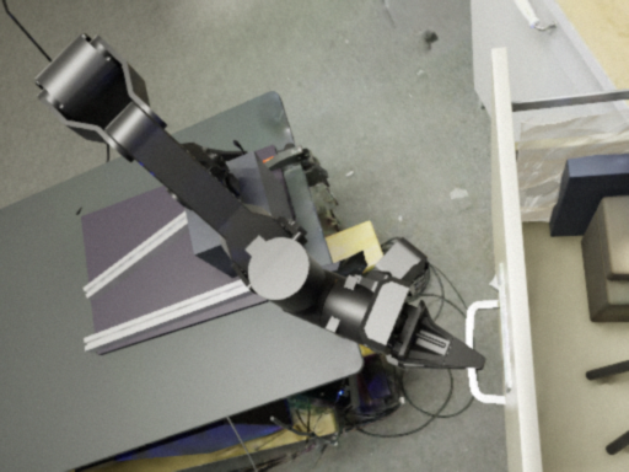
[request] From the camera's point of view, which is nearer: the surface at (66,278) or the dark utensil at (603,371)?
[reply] The dark utensil at (603,371)
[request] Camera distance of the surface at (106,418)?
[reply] 1030 mm
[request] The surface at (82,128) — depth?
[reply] 509 mm
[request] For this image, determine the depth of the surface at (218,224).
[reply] 558 mm
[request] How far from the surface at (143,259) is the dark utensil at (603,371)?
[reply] 829 mm
